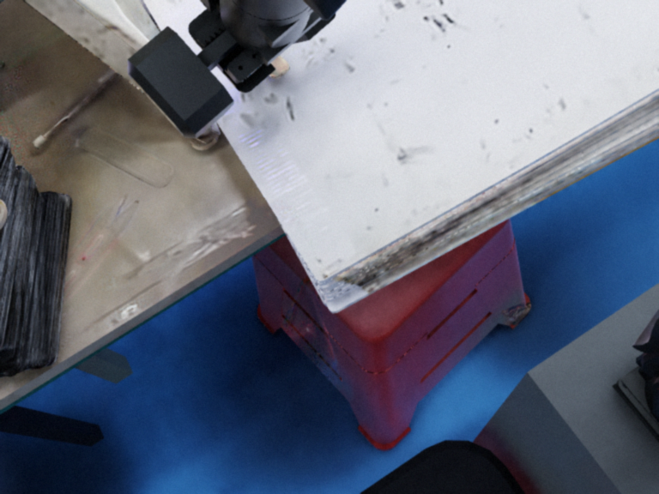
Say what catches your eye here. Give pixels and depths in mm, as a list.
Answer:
- white board [537, 172]: 446 mm

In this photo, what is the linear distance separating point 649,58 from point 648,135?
5.6cm

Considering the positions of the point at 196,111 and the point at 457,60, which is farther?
the point at 457,60

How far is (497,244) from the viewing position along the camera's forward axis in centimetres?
82.2

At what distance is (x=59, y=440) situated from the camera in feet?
3.660

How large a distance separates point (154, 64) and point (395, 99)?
0.180 metres

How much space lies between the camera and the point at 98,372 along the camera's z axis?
1182mm

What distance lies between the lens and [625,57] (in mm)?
455

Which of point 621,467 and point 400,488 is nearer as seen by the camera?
point 621,467

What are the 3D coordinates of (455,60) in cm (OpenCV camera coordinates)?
(9.7, -14.3, 47.5)

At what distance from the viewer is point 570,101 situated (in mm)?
448

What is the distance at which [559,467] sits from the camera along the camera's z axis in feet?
1.679

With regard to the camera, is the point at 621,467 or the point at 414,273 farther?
the point at 414,273

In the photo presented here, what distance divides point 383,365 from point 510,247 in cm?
24.9

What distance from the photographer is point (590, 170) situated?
46.8cm

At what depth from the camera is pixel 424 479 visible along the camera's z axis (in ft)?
2.134

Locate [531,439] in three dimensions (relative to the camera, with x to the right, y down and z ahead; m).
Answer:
(0.179, 0.171, 0.548)

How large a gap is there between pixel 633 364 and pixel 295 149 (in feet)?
0.929
